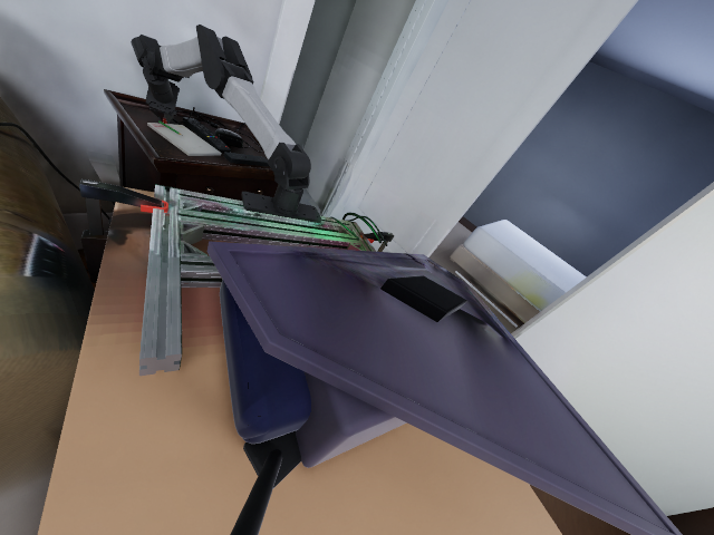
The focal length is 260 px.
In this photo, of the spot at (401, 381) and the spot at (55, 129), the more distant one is the spot at (55, 129).
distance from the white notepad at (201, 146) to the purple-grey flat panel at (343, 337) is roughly 0.93m
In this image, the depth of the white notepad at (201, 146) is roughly 0.90m.
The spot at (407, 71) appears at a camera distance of 1.71m.
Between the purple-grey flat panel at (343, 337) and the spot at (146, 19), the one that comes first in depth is the purple-grey flat panel at (343, 337).
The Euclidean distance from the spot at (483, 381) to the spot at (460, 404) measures 0.07m.
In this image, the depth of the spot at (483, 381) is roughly 0.38m.
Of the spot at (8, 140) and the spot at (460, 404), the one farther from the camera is the spot at (8, 140).
